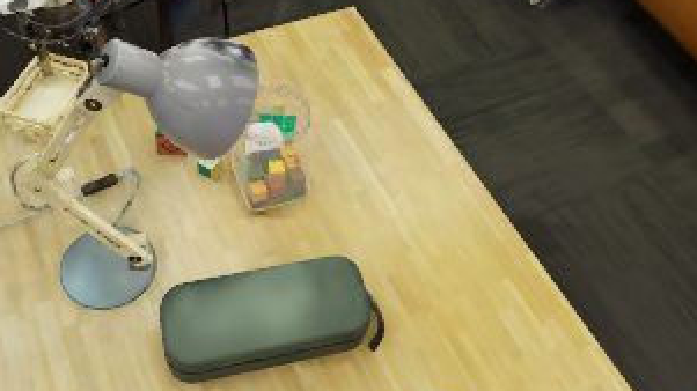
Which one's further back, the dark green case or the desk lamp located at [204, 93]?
The dark green case is more distant.
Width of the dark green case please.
14.2 centimetres, roughly.
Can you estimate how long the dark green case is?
I'd guess 31.4 centimetres.
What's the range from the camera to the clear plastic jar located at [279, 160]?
Estimated at 126.0 centimetres.
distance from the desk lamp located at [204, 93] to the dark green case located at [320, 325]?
Close to 43.1 centimetres.
